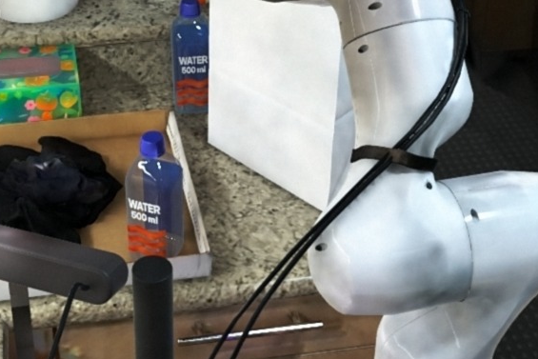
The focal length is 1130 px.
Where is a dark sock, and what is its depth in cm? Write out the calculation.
Pixel: (61, 175)
Edges: (28, 157), (106, 196)
Apparent size = √((106 - 28)² + (196 - 157)²) = 87 px
True size ≈ 12.2 cm
Depth = focal length · true size / apparent size = 1130 · 12.2 / 87 = 158.5 cm
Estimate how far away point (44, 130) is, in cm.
163.9
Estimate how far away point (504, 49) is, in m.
3.388
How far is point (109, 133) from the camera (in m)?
1.662
